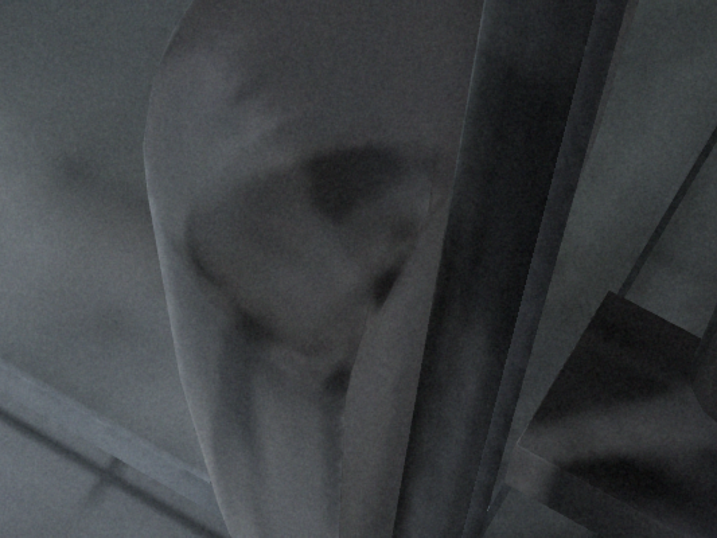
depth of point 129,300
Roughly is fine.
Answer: Approximately 1.06 m
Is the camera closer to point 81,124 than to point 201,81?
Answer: No
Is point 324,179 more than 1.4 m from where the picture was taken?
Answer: No
